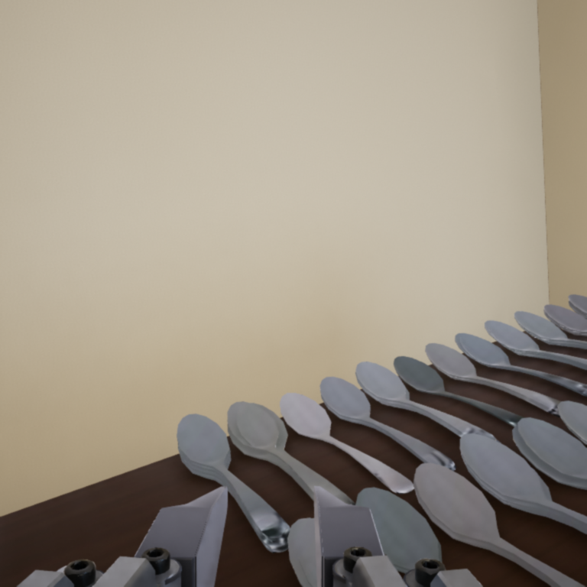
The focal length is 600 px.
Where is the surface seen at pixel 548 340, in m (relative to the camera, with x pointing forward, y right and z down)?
(0.743, 0.313, 0.058)

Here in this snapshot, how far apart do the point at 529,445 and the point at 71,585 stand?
43.1cm

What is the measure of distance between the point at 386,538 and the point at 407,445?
0.134 metres

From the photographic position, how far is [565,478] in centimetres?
44.8

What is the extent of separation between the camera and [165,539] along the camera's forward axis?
127 mm

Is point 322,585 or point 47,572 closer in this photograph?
point 47,572

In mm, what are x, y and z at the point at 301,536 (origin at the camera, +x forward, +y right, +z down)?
(383, 5, 154)

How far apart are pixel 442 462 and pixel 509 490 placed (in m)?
0.068

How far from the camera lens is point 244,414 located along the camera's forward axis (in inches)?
23.15

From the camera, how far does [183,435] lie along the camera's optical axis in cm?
55.4

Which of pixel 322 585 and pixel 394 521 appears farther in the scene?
pixel 394 521

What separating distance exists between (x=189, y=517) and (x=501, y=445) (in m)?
0.370

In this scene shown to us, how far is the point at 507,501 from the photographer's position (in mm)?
411

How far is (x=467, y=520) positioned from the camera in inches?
16.02

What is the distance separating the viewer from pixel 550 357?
26.82 inches

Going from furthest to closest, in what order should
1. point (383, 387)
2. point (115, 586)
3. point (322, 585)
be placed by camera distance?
point (383, 387) > point (322, 585) > point (115, 586)

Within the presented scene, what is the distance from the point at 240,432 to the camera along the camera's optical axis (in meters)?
0.562
